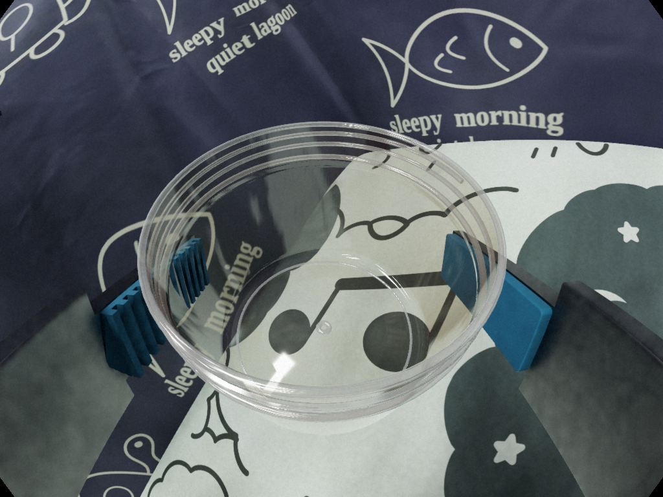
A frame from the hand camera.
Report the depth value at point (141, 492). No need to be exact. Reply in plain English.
The distance between the camera and point (141, 492) comes out to 25 centimeters.

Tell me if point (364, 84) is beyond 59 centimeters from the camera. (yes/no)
No

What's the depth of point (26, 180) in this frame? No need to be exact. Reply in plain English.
In this image, the depth of point (26, 180) is roughly 15 centimeters.

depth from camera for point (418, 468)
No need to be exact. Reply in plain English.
The camera depth at point (418, 468) is 15 centimeters.

